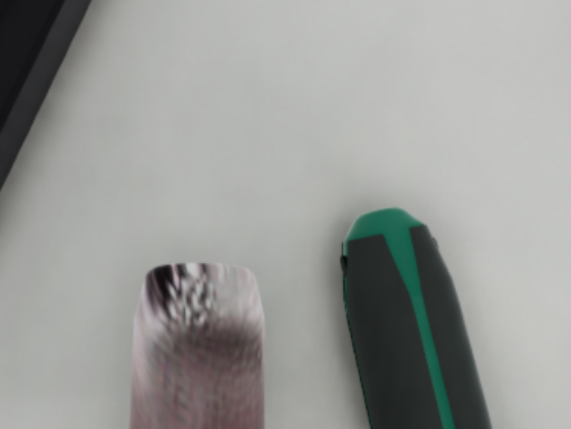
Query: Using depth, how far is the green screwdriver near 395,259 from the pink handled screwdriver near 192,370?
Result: Close to 55 mm.
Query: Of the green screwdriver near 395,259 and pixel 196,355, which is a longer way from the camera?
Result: The green screwdriver near 395,259 is further.
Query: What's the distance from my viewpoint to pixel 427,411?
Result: Estimated at 118 mm.
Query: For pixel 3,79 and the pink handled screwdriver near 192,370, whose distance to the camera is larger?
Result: Farther: pixel 3,79
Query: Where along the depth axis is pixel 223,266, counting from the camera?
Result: 85 mm.
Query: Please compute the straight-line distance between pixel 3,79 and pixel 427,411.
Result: Around 107 mm, point to point.
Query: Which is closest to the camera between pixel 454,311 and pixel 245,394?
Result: Closer: pixel 245,394
